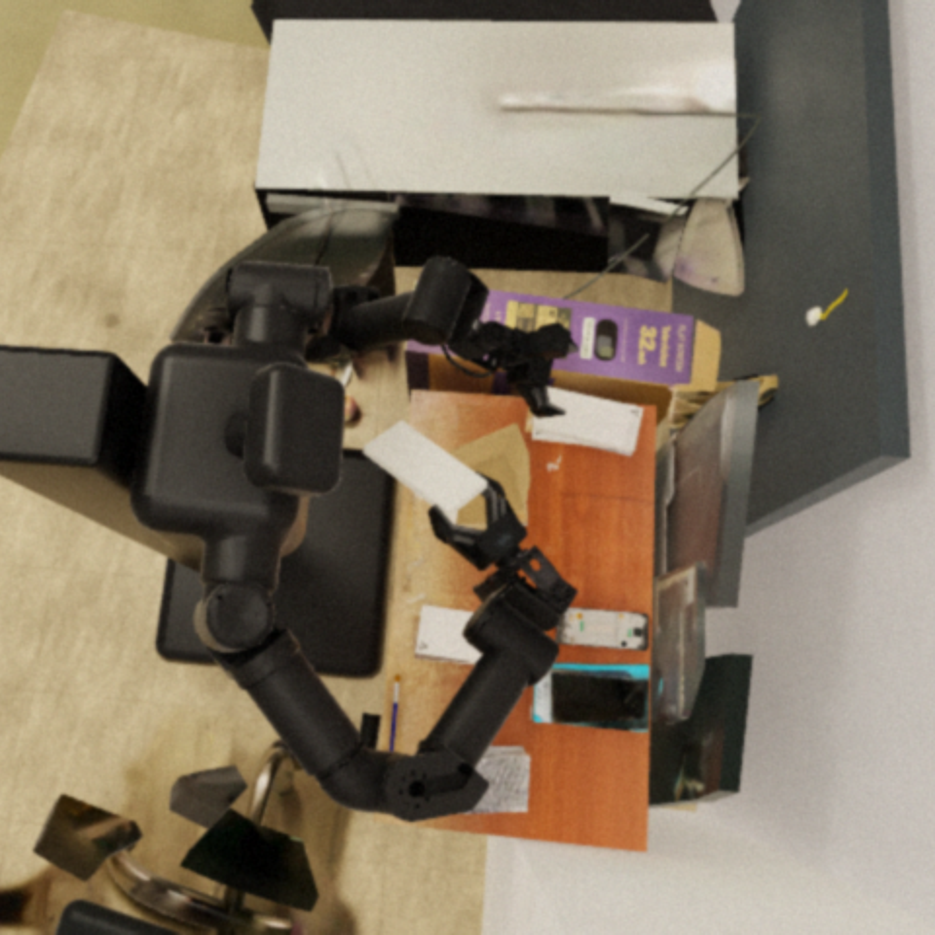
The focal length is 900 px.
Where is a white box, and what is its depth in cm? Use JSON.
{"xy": [443, 482], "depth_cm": 133.6}
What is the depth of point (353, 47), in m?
1.977
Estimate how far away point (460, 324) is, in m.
1.407
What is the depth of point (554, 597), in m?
1.263
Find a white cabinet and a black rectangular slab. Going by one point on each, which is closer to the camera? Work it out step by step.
White cabinet: at (509, 119), depth ≈ 190.6 cm
Black rectangular slab: at (626, 694), depth ≈ 149.6 cm
Comparison: 149.6 < 190.6
Closer: black rectangular slab
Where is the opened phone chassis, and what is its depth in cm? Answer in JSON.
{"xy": [608, 628], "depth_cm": 157.9}
